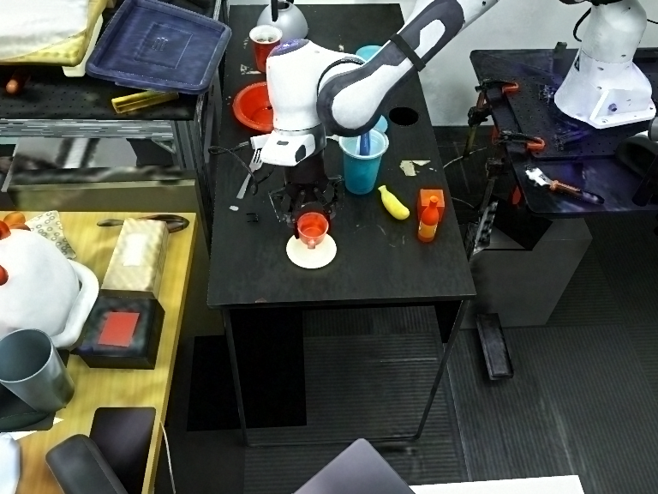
[request] I need to know: is the small carton at (123, 272) nearer the camera than the gray tumbler at (20, 361) is?
[reply] no
[request] Which one's nearer, the bar clamp at (482, 113) or the black box at (136, 322)?
[reply] the black box
[request] ok so the red-pink mug at (310, 237) and the spot at pixel (557, 95), which one is further away from the camera in this shot
[reply] the spot at pixel (557, 95)
[request] Which is closest to the camera between the spot at pixel (415, 193) and the spot at pixel (228, 357)?
[reply] the spot at pixel (415, 193)
[request] For the dark blue plastic lid at (137, 35) and the spot at pixel (168, 243), which is farther from the camera?
[reply] the dark blue plastic lid at (137, 35)
[request] Is the spot at pixel (2, 120) out past 0.5 m from the camera?
[reply] yes
